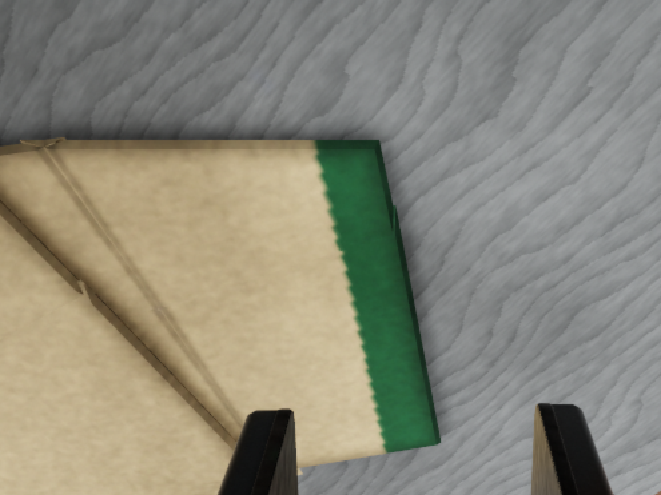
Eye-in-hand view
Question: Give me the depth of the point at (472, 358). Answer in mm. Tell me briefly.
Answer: Looks like 265mm.

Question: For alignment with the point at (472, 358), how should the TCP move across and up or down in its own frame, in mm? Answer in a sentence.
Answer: Go 15mm to the right and 33mm down.

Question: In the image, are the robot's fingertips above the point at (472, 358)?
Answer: No.

